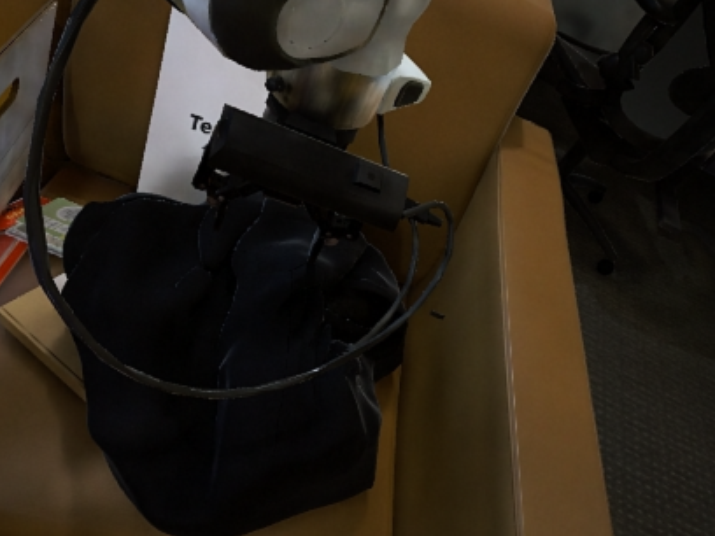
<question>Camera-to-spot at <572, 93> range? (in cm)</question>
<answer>about 159.4 centimetres</answer>
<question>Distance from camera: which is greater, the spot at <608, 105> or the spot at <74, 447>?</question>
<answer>the spot at <608, 105></answer>
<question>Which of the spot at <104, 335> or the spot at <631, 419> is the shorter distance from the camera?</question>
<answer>the spot at <104, 335></answer>
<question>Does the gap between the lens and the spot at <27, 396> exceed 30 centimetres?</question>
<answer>yes</answer>
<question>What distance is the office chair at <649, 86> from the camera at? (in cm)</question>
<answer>about 150.3 centimetres</answer>
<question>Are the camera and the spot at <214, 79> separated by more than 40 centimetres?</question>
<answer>yes</answer>
